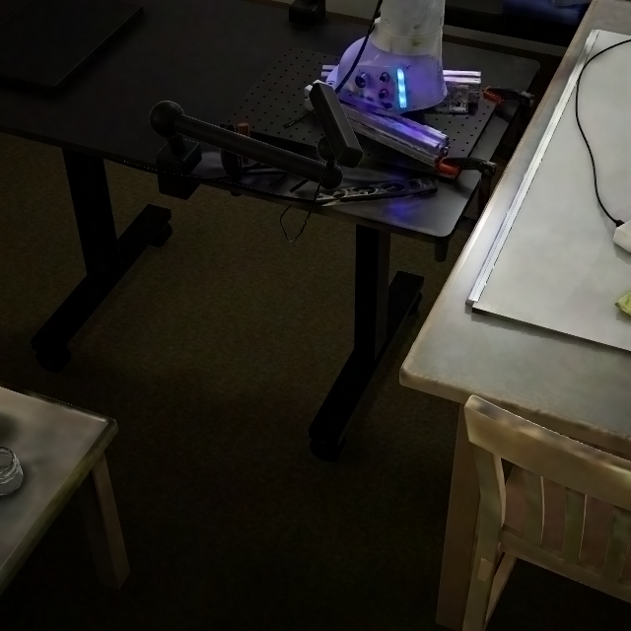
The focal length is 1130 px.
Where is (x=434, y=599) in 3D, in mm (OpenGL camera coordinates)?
(233, -557, -2215)

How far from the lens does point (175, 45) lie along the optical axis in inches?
91.99

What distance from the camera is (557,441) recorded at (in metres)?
1.34

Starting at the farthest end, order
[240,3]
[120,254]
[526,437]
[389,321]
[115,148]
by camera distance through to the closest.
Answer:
[120,254] → [389,321] → [240,3] → [115,148] → [526,437]

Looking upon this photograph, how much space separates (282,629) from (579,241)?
3.089 ft

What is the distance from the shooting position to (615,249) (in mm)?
1799

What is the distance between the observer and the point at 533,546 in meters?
1.65

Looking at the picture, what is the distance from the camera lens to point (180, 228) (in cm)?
306.3

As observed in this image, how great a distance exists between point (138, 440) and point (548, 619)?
0.96 metres

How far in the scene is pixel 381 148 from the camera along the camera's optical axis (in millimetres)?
2041

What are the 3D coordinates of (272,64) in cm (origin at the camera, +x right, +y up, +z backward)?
(-8.5, 50.0, -225.4)

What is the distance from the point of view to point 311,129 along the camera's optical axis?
6.847ft

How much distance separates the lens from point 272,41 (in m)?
2.34

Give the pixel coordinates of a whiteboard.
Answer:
(578, 272)

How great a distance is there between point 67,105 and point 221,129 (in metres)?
0.61

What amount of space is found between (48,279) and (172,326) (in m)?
0.38

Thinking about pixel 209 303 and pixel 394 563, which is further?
pixel 209 303

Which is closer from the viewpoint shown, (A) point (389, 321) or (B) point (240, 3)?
(B) point (240, 3)
